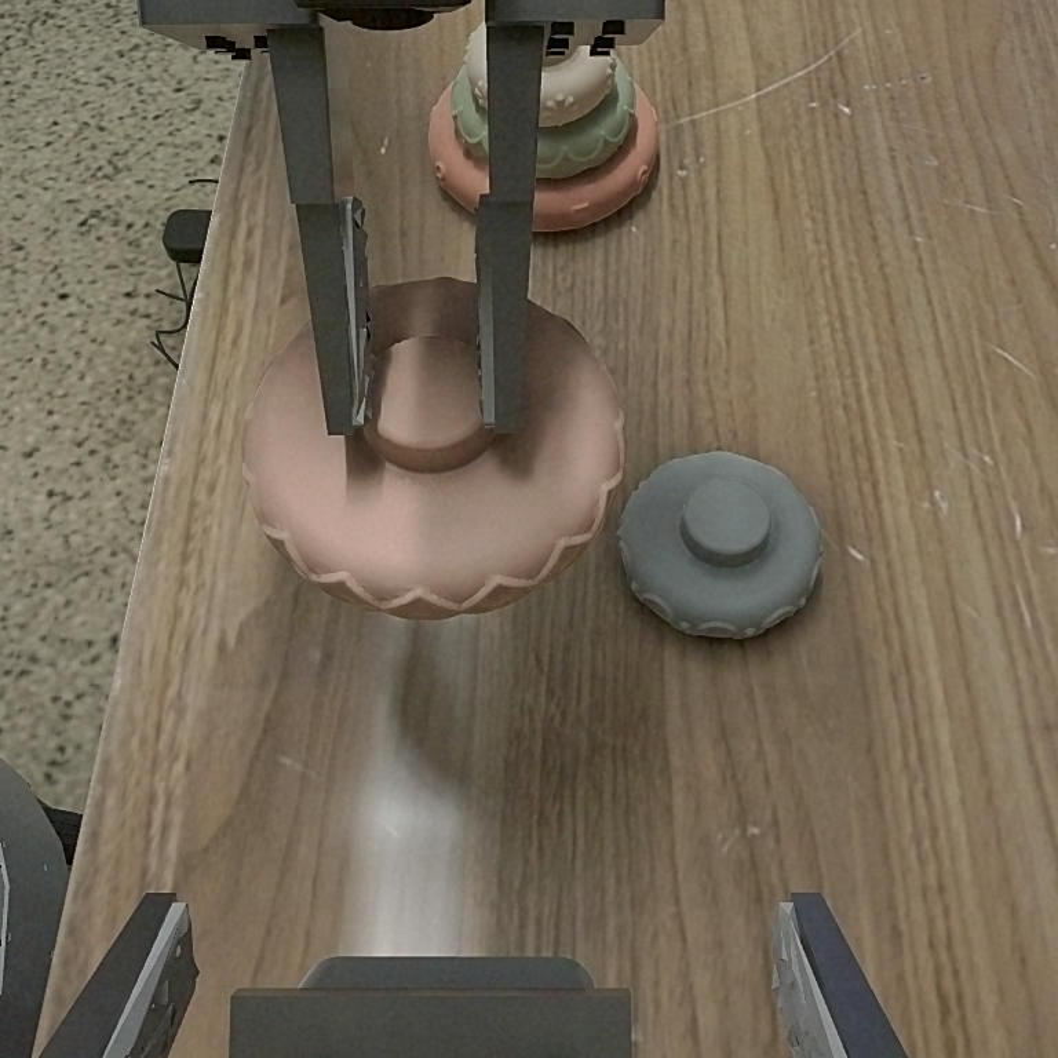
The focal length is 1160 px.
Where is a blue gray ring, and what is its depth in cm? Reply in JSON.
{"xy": [736, 564], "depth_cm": 33.7}
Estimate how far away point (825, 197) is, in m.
0.430
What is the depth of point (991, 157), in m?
0.439
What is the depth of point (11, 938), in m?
0.816
